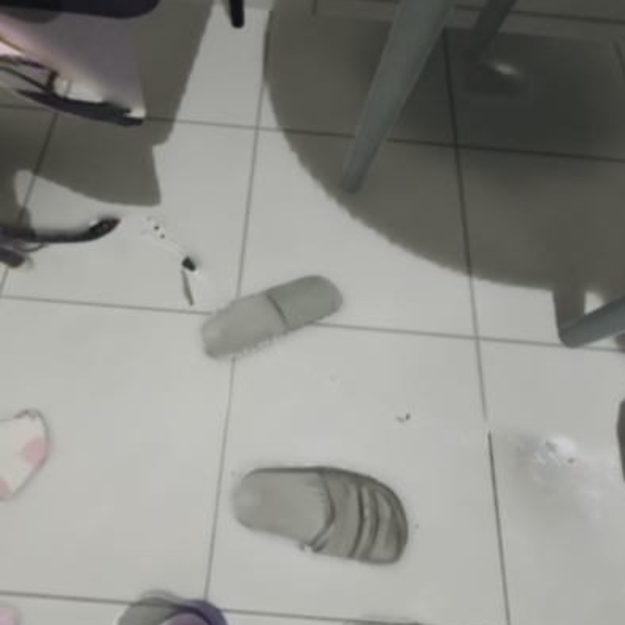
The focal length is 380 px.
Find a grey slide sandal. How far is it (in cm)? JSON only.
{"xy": [332, 502], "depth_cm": 61.0}
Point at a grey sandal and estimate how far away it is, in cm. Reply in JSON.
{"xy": [224, 332], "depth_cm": 70.1}
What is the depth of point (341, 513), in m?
0.576
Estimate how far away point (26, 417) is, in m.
0.647
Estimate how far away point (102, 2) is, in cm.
43.0
